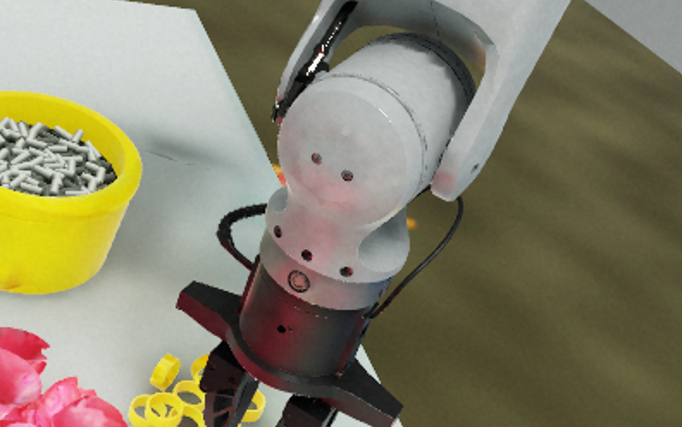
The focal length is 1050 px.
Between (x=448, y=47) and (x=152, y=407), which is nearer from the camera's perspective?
(x=448, y=47)

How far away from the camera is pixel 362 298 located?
1.841 ft

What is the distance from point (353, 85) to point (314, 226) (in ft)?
0.258

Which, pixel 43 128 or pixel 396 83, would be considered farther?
pixel 43 128

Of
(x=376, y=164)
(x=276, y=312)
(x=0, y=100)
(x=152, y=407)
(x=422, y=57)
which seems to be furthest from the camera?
(x=0, y=100)

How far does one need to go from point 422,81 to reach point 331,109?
0.055 meters

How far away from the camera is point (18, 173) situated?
0.753 meters

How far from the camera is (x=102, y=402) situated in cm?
63.0

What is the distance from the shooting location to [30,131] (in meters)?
0.800

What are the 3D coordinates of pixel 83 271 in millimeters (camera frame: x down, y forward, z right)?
(43, 777, -194)

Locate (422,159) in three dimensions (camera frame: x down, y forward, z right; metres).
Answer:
(-0.025, 0.498, 0.038)

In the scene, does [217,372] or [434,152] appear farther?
[217,372]

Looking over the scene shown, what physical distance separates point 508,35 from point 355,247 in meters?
0.126

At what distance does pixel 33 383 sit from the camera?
0.619 m

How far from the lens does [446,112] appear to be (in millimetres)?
521

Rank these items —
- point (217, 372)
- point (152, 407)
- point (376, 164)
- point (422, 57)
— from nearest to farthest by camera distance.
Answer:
point (376, 164), point (422, 57), point (217, 372), point (152, 407)

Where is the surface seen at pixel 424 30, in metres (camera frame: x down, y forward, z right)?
(-0.098, 0.566, 0.044)

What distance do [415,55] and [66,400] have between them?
1.060 ft

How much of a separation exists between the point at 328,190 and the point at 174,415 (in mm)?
282

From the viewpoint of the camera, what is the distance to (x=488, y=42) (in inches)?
19.95

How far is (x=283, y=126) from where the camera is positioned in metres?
0.506

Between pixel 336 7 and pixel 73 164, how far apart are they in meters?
0.323

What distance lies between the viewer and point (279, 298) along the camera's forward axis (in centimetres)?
56.8
